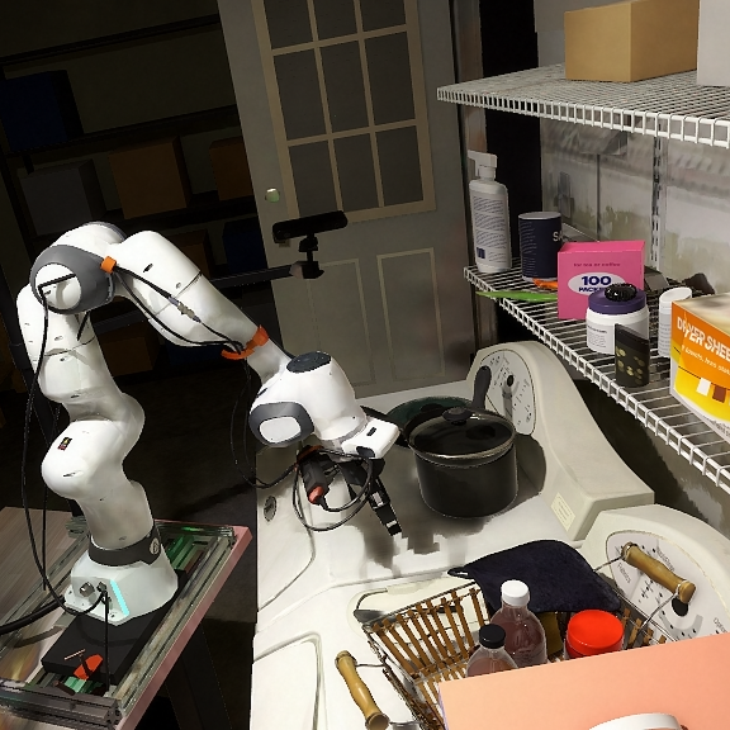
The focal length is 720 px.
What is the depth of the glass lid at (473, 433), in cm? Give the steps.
Physical size ≈ 18.9 cm
Edge pixels: (410, 433), (515, 433)
Apparent size = 515 - 410 = 105 px
Depth = focal length * physical size / apparent size = 720 * 18.9 / 105 = 129.6 cm
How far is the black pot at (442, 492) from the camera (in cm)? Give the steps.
Physical size ≈ 17.6 cm
Edge pixels: (419, 487), (516, 477)
Apparent size = sqrt((516 - 419)^2 + (487 - 477)^2) = 98 px
Depth = focal length * physical size / apparent size = 720 * 17.6 / 98 = 129.3 cm
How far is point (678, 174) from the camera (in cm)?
135.3
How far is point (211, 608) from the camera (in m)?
2.575
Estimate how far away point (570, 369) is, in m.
2.029
